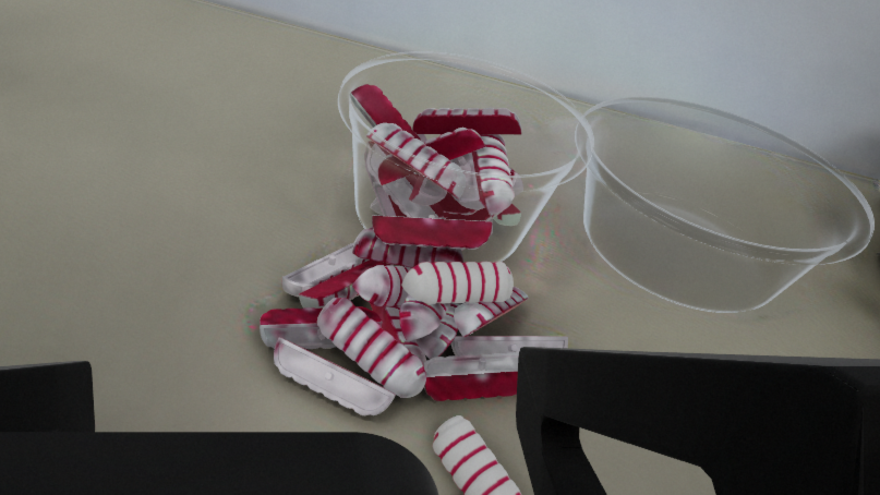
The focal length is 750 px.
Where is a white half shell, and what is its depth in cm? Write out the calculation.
Location: (294, 366)
Endpoints: (273, 352), (387, 408)
Size in the image = sqrt((387 - 273)**2 + (408 - 352)**2) = 127 px
Physical size ~ 5.2 cm
Distance from the camera = focal length * physical size / size in the image = 750 * 5.2 / 127 = 30.7 cm
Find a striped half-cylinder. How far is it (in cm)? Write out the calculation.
Location: (469, 477)
Endpoints: (453, 479), (491, 451)
Size in the image = sqrt((491 - 453)**2 + (479 - 451)**2) = 47 px
Physical size ~ 1.8 cm
Distance from the camera = focal length * physical size / size in the image = 750 * 1.8 / 47 = 28.7 cm
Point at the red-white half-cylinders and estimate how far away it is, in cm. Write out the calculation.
Location: (447, 370)
Endpoints: (470, 355), (473, 399)
Size in the image = sqrt((473 - 470)**2 + (399 - 355)**2) = 44 px
Physical size ~ 1.8 cm
Distance from the camera = focal length * physical size / size in the image = 750 * 1.8 / 44 = 30.7 cm
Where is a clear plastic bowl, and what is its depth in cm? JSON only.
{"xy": [691, 190], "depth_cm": 45.6}
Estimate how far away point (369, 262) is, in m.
0.356
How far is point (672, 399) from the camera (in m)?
0.073
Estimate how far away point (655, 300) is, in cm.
38.2
